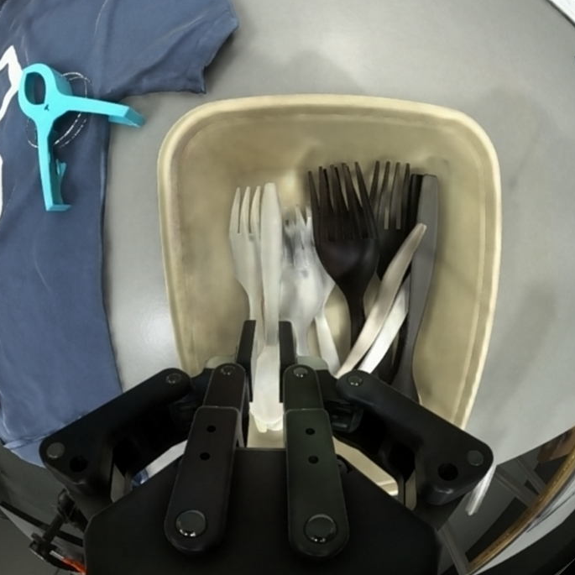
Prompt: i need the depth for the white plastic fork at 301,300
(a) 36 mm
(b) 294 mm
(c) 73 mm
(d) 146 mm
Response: d

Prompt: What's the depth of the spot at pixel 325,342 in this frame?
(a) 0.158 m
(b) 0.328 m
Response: a

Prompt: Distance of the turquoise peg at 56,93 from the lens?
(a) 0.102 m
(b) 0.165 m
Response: a

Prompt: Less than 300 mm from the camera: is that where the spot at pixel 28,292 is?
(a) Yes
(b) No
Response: a

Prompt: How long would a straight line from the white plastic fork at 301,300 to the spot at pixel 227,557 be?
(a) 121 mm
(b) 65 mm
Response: a

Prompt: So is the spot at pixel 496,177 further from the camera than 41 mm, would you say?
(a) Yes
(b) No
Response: a

